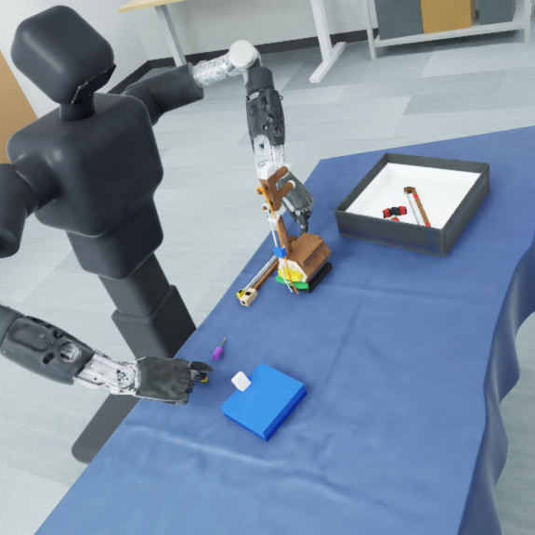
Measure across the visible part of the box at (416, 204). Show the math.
True span ≈ 28.6 cm
Edges: (345, 197), (475, 211)
Span in the image = √((475 - 345)² + (211 - 197)²) = 131 px
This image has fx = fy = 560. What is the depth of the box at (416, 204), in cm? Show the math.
Distance = focal length · true span / span in the image = 560 · 28.6 / 131 = 122.3 cm
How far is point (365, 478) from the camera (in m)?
0.833
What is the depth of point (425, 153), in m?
1.490
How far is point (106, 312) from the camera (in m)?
2.549
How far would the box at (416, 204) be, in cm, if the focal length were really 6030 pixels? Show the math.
Distance = focal length · true span / span in the image = 6030 · 28.6 / 131 = 1316.5 cm
